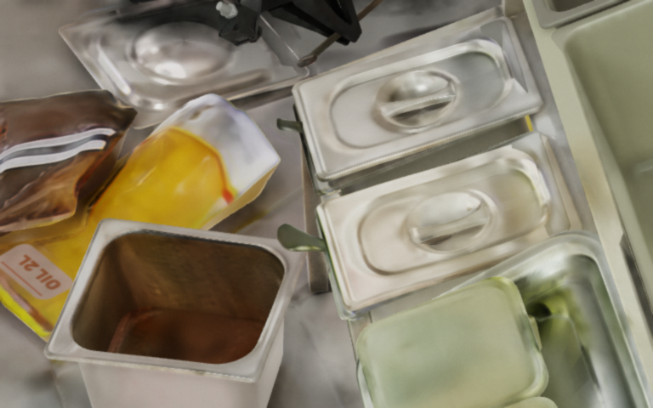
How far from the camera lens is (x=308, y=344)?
2172mm

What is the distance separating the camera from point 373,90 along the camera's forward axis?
2.014 m

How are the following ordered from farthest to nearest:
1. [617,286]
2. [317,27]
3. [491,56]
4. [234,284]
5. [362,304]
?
[317,27] > [234,284] > [491,56] > [362,304] > [617,286]

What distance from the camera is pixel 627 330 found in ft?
5.708

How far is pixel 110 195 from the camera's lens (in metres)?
2.253

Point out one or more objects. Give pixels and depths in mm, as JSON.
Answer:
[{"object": "steel pan lid", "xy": [460, 223], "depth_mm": 1897}, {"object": "lidded steel food pan", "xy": [557, 223], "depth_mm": 1865}]

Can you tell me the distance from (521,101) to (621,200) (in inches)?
5.86

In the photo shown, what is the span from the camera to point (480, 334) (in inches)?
69.96

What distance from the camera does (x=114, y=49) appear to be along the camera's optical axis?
242.0cm

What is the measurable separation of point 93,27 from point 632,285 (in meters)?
0.870

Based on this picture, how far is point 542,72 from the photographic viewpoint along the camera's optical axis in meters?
1.979

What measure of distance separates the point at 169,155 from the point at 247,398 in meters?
0.294

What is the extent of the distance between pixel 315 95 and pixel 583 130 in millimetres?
271

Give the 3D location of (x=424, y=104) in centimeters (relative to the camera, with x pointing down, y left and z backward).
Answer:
(-7.4, -7.4, -199.5)

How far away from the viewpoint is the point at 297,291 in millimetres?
2217

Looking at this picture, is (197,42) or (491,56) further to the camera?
(197,42)

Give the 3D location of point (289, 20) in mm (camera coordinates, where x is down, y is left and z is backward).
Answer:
(-157, 32, -2278)

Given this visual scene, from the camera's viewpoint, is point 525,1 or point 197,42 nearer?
point 525,1
